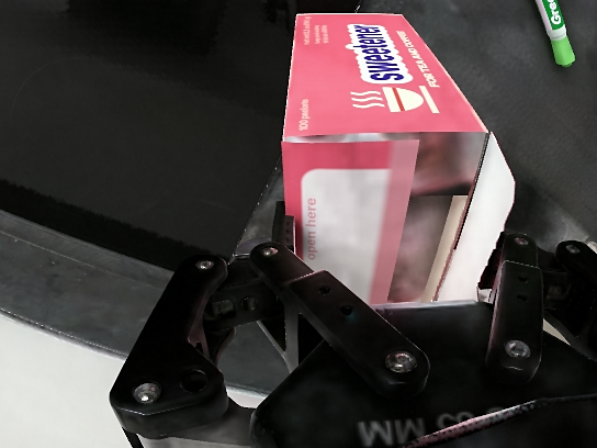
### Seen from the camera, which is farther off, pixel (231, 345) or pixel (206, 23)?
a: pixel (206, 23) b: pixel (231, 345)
b: pixel (231, 345)

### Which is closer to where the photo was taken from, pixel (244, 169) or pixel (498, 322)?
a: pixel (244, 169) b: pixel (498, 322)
b: pixel (498, 322)

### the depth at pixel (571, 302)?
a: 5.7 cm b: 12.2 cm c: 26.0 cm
b: 12.2 cm

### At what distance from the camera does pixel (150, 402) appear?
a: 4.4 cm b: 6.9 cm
b: 6.9 cm

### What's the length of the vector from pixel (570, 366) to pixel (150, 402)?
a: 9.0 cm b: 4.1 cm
a: 9.0 cm

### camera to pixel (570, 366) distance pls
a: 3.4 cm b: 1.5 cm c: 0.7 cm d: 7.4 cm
d: 7.4 cm

